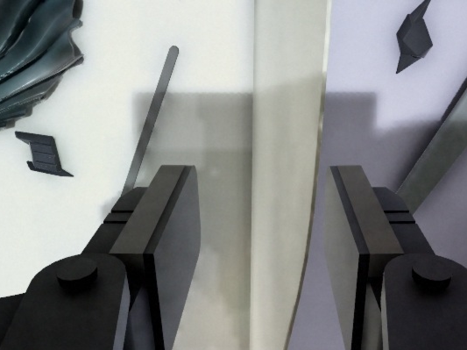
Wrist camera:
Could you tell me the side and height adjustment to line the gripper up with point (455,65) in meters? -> right: 0.076 m and up: 0.012 m
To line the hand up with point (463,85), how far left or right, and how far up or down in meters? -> right: 0.081 m and up: 0.003 m
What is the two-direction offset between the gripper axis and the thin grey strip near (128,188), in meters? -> left: 0.059 m and down: 0.039 m
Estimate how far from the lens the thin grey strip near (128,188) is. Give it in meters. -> 0.207 m
